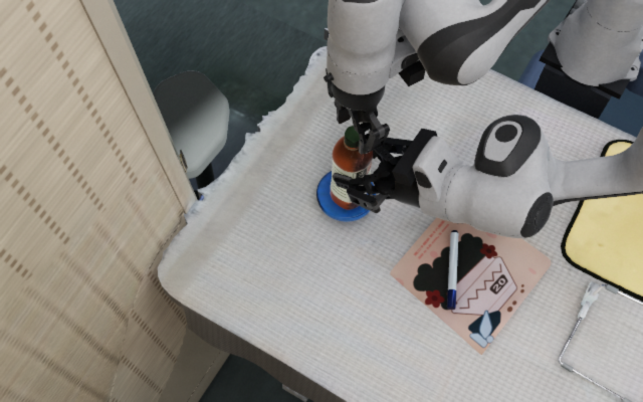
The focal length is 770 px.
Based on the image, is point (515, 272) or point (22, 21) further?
point (515, 272)

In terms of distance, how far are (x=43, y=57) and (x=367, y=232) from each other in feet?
2.185

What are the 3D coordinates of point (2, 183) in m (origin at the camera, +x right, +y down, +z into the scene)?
(-0.357, -0.020, 0.866)

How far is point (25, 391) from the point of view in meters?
1.113

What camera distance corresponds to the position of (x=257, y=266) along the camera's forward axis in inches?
51.55

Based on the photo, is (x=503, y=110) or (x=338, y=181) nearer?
(x=338, y=181)

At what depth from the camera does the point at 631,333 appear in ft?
4.169

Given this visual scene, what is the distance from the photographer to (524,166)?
3.589ft

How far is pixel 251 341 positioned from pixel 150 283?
0.229 m

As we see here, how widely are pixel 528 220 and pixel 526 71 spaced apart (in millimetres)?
1123

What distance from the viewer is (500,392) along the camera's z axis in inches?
48.00

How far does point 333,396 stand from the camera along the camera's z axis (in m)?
1.223

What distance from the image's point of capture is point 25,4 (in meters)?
0.784

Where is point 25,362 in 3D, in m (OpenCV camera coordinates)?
(-0.412, 0.224, 1.078)

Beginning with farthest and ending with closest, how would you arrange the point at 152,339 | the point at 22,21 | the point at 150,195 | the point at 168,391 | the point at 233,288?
the point at 168,391 → the point at 152,339 → the point at 233,288 → the point at 150,195 → the point at 22,21

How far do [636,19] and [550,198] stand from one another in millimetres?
475

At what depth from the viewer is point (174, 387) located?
67.36 inches
